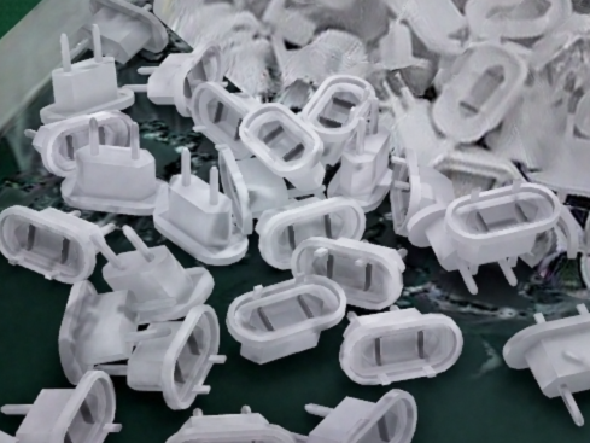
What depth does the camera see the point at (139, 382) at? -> 617 mm
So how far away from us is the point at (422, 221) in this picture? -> 687 mm
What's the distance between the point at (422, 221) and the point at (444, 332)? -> 67 mm
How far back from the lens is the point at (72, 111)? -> 758 mm
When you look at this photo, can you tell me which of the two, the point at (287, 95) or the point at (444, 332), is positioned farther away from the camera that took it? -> the point at (287, 95)
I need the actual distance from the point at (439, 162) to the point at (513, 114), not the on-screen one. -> 37 mm
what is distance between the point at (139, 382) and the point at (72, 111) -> 183 mm
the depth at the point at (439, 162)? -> 720 mm
